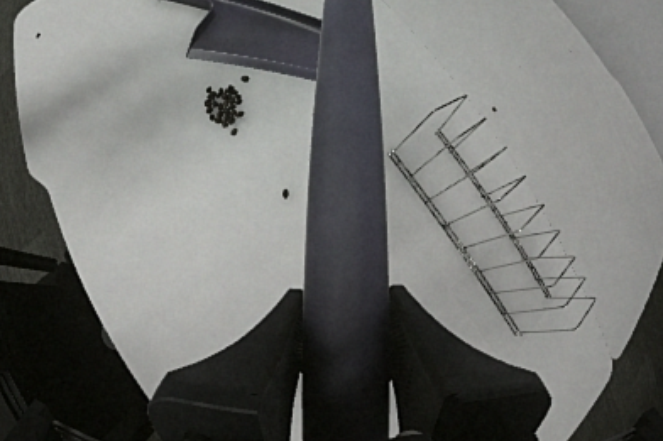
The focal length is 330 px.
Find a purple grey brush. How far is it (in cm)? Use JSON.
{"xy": [352, 291], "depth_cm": 9.6}
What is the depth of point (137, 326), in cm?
29.0
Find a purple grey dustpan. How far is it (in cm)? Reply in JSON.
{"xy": [234, 38], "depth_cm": 38.9}
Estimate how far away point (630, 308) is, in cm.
46.4
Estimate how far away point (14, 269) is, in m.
0.79
